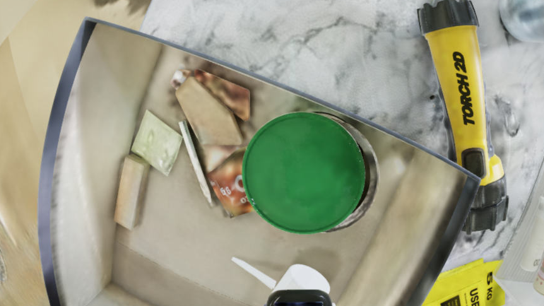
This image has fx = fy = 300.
**Please report the distance between the lens and the grey tumbler seen at <525, 11>. Give it in centimetres.**
21.4

**Give your best guess for how wide the green round lid seen at <288, 178> is. Give it in centimetres.**
8.6

**The green round lid seen at <288, 178> from the light green sachet seen at <148, 146>, distance in centimetres?**
15.6

